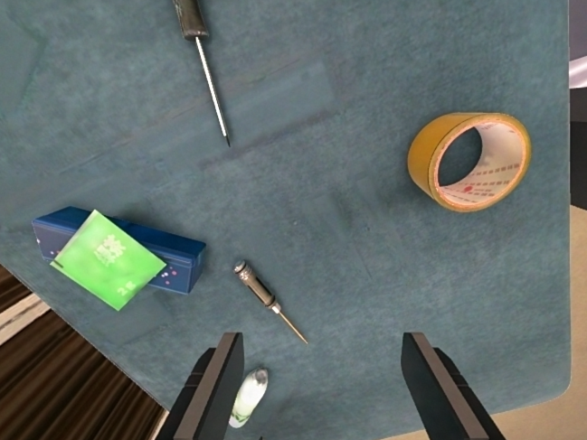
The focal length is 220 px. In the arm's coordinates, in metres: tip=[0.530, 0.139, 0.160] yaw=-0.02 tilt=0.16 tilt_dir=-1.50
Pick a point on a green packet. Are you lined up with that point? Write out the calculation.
Green packet: pixel (115, 257)
Spot straight below the gripper: (312, 199)
Offset right in the image ≈ -0.209 m
Offset up in the image ≈ -0.044 m
Image right, in the arm's axes = (cos(yaw), sin(yaw)) = (cos(-0.02), sin(-0.02)) = (1.000, -0.020)
Image up, in the arm's axes = (-sin(yaw), cos(yaw)) = (0.020, 1.000)
Move = offset right × image right + offset up × image up = -0.209 × (1.000, -0.020) + (-0.044) × (0.020, 1.000) = (-0.210, -0.040) m
Goal = tip + move = (0.530, 0.139) + (-0.210, -0.040) = (0.320, 0.099) m
Distance to move = √((-0.210)² + (-0.040)²) = 0.214 m
Lined up (within 0.02 m)? 0.214 ≥ 0.02, so no
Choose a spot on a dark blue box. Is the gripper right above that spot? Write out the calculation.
Dark blue box: pixel (193, 248)
Spot straight below the gripper: (312, 199)
Offset right in the image ≈ -0.143 m
Offset up in the image ≈ -0.054 m
Image right, in the arm's axes = (cos(yaw), sin(yaw)) = (cos(-0.02), sin(-0.02)) = (1.000, -0.020)
Image up, in the arm's axes = (-sin(yaw), cos(yaw)) = (0.020, 1.000)
Move = offset right × image right + offset up × image up = -0.143 × (1.000, -0.020) + (-0.054) × (0.020, 1.000) = (-0.144, -0.051) m
Goal = tip + move = (0.530, 0.139) + (-0.144, -0.051) = (0.386, 0.088) m
Distance to move = √((-0.144)² + (-0.051)²) = 0.153 m
Lined up (within 0.02 m)? 0.153 ≥ 0.02, so no
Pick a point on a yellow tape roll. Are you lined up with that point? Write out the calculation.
Yellow tape roll: pixel (493, 180)
Spot straight below the gripper: (312, 199)
Offset right in the image ≈ 0.183 m
Offset up in the image ≈ 0.033 m
Image right, in the arm's axes = (cos(yaw), sin(yaw)) = (cos(-0.02), sin(-0.02)) = (1.000, -0.020)
Image up, in the arm's axes = (-sin(yaw), cos(yaw)) = (0.020, 1.000)
Move = offset right × image right + offset up × image up = 0.183 × (1.000, -0.020) + 0.033 × (0.020, 1.000) = (0.184, 0.029) m
Goal = tip + move = (0.530, 0.139) + (0.184, 0.029) = (0.714, 0.168) m
Distance to move = √(0.184² + 0.029²) = 0.186 m
Lined up (within 0.02 m)? 0.186 ≥ 0.02, so no
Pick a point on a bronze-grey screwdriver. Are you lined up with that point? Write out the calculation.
Bronze-grey screwdriver: pixel (261, 295)
Spot straight below the gripper: (312, 199)
Offset right in the image ≈ -0.067 m
Offset up in the image ≈ -0.129 m
Image right, in the arm's axes = (cos(yaw), sin(yaw)) = (cos(-0.02), sin(-0.02)) = (1.000, -0.020)
Image up, in the arm's axes = (-sin(yaw), cos(yaw)) = (0.020, 1.000)
Move = offset right × image right + offset up × image up = -0.067 × (1.000, -0.020) + (-0.129) × (0.020, 1.000) = (-0.070, -0.128) m
Goal = tip + move = (0.530, 0.139) + (-0.070, -0.128) = (0.460, 0.011) m
Distance to move = √((-0.070)² + (-0.128)²) = 0.146 m
Lined up (within 0.02 m)? 0.146 ≥ 0.02, so no
